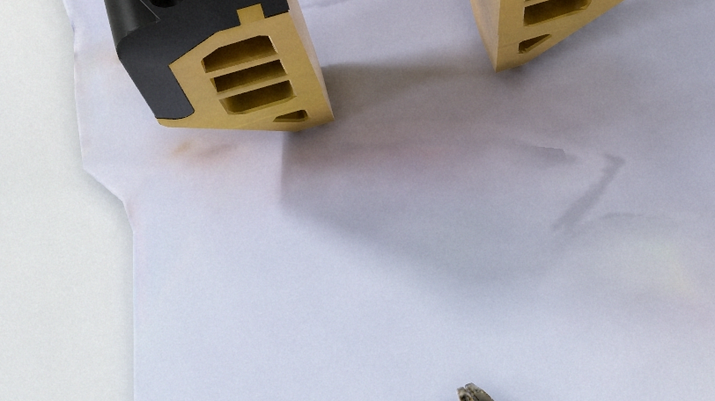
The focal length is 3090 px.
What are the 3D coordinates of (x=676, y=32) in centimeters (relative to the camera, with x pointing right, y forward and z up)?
(5.2, 49.9, 2.7)

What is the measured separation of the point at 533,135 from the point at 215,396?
7.0 centimetres

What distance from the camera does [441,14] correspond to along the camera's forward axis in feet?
1.689

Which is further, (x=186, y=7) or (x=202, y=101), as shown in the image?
(x=202, y=101)

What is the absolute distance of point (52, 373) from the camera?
1.536ft

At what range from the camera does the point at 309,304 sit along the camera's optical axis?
0.464 metres

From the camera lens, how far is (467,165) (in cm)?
48.2

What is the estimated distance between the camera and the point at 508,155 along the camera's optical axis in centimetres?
48.2

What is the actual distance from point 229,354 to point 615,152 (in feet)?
0.226

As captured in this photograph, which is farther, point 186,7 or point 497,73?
point 497,73

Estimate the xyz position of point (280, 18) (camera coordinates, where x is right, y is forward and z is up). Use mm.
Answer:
(-11, 444, 26)

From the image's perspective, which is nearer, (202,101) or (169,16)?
(169,16)

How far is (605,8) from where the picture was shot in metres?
0.483

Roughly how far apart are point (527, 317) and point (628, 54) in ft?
0.206

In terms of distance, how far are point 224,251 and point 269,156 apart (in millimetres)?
23

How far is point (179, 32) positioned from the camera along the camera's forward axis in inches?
17.37

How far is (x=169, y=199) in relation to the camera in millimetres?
490

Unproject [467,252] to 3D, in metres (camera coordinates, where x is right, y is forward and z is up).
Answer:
(0.017, 0.466, -0.008)

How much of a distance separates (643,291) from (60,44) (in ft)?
0.430

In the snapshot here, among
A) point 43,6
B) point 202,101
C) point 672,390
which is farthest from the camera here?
point 43,6

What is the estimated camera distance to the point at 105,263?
1.595 feet

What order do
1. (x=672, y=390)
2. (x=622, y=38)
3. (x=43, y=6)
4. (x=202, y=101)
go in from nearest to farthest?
(x=672, y=390)
(x=202, y=101)
(x=622, y=38)
(x=43, y=6)
